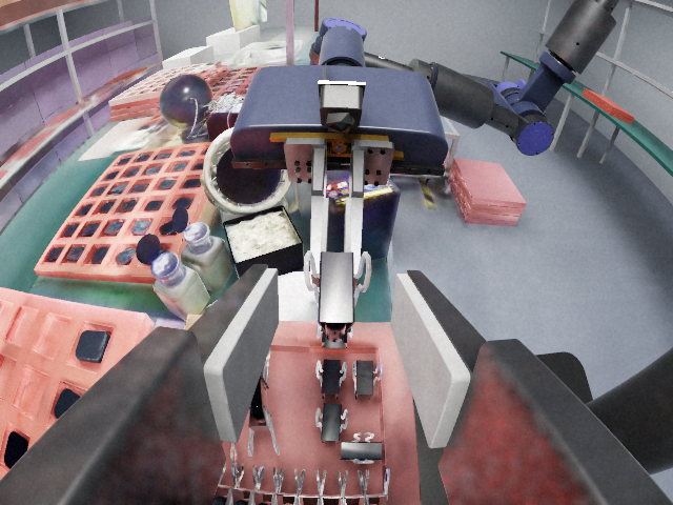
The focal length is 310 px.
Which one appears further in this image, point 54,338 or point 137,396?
point 54,338

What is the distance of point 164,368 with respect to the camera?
0.098 ft

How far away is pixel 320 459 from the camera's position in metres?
0.214

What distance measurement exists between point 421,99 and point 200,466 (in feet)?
0.788

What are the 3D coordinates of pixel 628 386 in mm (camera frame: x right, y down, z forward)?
(393, 181, 249)

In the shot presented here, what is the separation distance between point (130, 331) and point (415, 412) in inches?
23.05

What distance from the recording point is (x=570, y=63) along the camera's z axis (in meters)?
0.309

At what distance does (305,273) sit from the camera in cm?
10.8

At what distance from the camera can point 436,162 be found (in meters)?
0.212

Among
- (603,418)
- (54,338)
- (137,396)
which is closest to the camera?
(137,396)

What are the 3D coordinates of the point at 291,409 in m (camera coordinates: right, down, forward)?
(-0.039, 0.138, 0.243)

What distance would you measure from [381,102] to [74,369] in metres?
0.360

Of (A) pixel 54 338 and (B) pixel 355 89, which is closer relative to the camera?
(B) pixel 355 89

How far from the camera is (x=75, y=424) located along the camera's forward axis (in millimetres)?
18

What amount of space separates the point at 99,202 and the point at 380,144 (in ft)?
2.191

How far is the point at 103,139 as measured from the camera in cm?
82.5

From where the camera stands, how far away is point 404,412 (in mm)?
232
